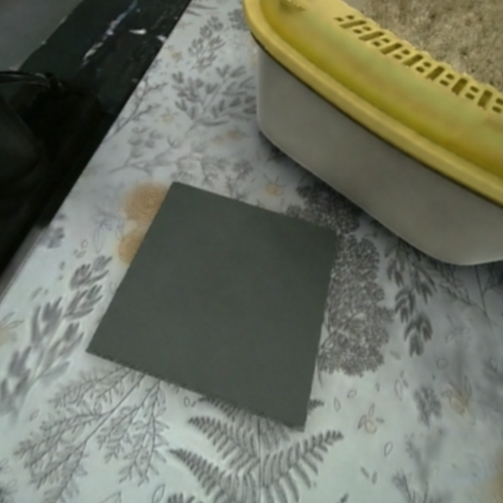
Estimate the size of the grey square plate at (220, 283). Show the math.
Real size ≈ 12.6 cm
Edges: (130, 262), (320, 332)
Size in the image = √((320 − 130)² + (332 − 262)²) = 202 px
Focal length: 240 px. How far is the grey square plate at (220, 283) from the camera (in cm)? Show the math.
Distance from the camera = focal length × real size ÷ size in the image = 240 × 12.6 ÷ 202 = 15.0 cm
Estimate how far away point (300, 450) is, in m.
0.143
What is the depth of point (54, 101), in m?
0.216
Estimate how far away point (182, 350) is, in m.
0.138
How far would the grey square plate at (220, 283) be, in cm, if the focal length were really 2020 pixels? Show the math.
Distance from the camera = focal length × real size ÷ size in the image = 2020 × 12.6 ÷ 202 = 126.0 cm
